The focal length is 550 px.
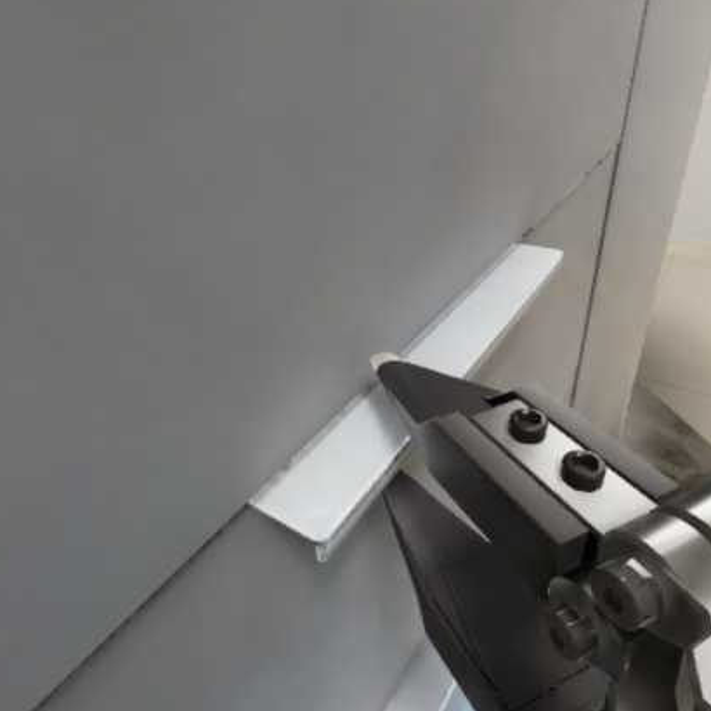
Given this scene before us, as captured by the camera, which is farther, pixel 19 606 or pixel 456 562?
pixel 456 562

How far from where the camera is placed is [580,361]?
0.41 meters

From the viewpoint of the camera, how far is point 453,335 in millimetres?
155

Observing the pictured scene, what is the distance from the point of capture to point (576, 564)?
0.07 m

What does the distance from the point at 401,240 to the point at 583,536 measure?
8.0 centimetres

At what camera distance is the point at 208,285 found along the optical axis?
0.267 ft

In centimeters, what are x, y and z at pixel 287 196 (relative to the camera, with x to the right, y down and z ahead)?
(-1.2, -2.7, 9.1)

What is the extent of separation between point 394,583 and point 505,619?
9.6cm

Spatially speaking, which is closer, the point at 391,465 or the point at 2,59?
the point at 2,59

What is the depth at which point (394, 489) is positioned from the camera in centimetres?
13.2

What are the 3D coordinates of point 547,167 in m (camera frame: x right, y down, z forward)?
(0.073, -0.074, 0.216)

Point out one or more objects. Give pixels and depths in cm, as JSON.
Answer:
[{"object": "grey cabinet", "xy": [666, 44], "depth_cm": 37.3}]

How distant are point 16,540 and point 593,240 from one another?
1.134 ft

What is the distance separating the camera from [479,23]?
0.441ft

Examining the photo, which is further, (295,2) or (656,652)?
(295,2)

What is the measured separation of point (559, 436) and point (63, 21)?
8.1 centimetres

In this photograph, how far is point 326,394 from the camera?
120 mm

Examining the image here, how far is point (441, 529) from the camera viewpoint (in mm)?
123
